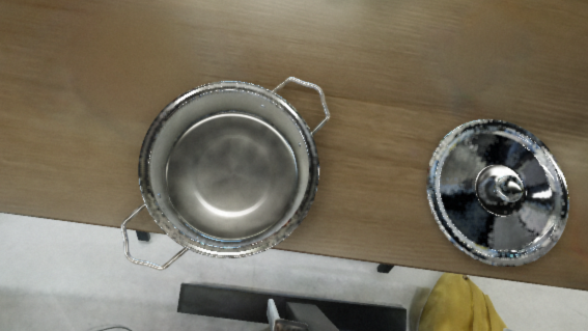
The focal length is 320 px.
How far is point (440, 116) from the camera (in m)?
0.222
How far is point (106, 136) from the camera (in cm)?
20.4
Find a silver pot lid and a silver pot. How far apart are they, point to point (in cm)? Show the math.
Silver pot lid: at (522, 219), depth ≈ 20.9 cm
Silver pot: at (253, 173), depth ≈ 20.5 cm
Offset across the image ≈ 18.0 cm
Depth offset = 20.9 - 20.5 = 0.4 cm
Distance = √(offset across the image² + depth offset²) = √(18.0² + 0.4²) = 18.0 cm
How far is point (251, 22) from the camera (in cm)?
22.4
